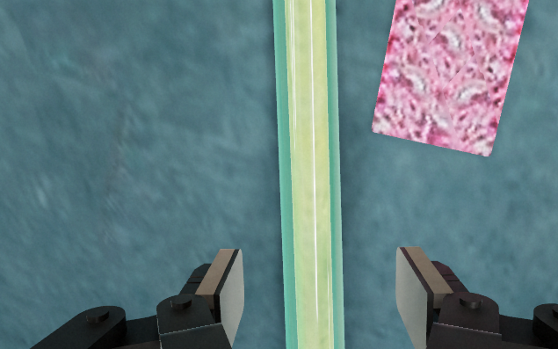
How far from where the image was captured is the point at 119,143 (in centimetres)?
22.0

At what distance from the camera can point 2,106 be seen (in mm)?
219

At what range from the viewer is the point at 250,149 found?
0.217 meters

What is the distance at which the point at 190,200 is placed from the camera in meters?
0.223

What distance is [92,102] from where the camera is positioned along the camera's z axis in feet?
0.710

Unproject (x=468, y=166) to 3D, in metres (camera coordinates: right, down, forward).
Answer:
(0.090, -0.004, 0.215)

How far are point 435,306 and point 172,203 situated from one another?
0.474 feet

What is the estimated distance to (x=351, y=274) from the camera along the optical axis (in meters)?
0.227

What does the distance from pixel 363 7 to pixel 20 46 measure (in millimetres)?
160

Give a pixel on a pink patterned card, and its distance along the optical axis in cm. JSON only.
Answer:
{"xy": [428, 103], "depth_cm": 20.9}

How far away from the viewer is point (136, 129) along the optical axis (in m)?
0.218

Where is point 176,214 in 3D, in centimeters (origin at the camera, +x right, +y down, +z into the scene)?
(-5.1, 2.0, 22.5)

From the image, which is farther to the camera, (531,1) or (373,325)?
(373,325)

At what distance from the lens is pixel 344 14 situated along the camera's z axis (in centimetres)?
20.5

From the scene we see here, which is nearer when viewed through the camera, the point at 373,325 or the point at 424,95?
the point at 424,95

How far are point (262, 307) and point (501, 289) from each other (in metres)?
0.119

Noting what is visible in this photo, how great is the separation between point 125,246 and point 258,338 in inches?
3.27
